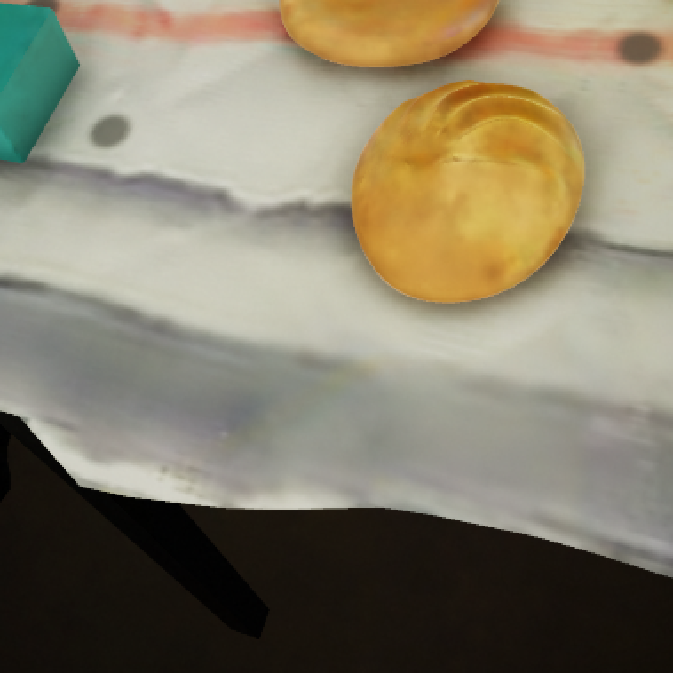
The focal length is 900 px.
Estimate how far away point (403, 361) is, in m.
0.14
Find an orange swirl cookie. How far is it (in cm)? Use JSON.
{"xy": [476, 212], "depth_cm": 14.3}
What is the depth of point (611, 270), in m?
0.14
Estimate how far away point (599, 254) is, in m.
0.15
